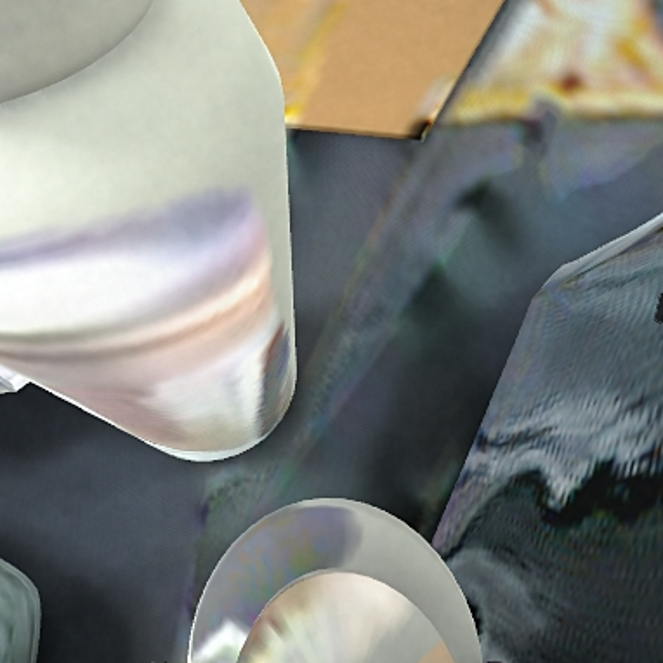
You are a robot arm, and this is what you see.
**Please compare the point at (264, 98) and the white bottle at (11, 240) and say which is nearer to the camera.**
The white bottle at (11, 240)

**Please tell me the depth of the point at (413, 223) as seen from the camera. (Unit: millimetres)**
275 mm

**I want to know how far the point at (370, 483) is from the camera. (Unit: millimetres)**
203 mm

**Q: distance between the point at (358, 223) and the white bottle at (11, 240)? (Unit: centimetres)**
23.5 cm

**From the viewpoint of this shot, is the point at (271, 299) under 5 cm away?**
No

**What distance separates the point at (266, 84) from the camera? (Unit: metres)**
0.075 m

